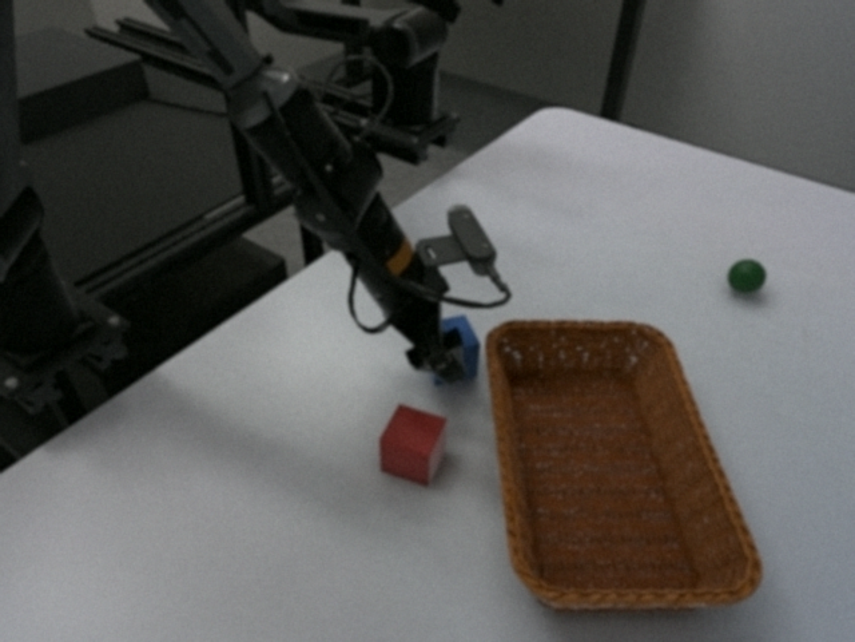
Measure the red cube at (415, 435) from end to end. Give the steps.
Actual span ≈ 6.5 cm
Edges: (400, 478), (424, 410)
Span in the image = √((424 - 400)² + (478 - 410)²) = 72 px
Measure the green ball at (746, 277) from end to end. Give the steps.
Actual span ≈ 4.2 cm
Edges: (746, 259), (746, 293)
Span in the image = 293 - 259 = 34 px
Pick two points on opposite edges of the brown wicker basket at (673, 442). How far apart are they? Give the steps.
Actual span ≈ 18.8 cm
Edges: (499, 477), (717, 452)
Span in the image = √((717 - 499)² + (477 - 452)²) = 219 px
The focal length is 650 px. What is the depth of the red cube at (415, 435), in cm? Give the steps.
Distance from the camera = focal length · actual span / span in the image = 650 · 6.5 / 72 = 58.7 cm
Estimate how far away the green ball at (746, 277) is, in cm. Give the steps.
Distance from the camera = focal length · actual span / span in the image = 650 · 4.2 / 34 = 80.3 cm
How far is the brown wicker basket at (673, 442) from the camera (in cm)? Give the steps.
Distance from the camera = focal length · actual span / span in the image = 650 · 18.8 / 219 = 55.8 cm
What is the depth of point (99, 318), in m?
0.66
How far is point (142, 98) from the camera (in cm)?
111.7
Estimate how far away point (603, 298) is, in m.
0.80
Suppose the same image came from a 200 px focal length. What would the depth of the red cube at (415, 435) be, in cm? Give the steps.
Distance from the camera = focal length · actual span / span in the image = 200 · 6.5 / 72 = 18.1 cm
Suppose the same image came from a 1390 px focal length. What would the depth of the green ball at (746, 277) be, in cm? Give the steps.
Distance from the camera = focal length · actual span / span in the image = 1390 · 4.2 / 34 = 171.7 cm
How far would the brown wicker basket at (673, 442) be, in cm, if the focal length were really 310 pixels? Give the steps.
Distance from the camera = focal length · actual span / span in the image = 310 · 18.8 / 219 = 26.6 cm
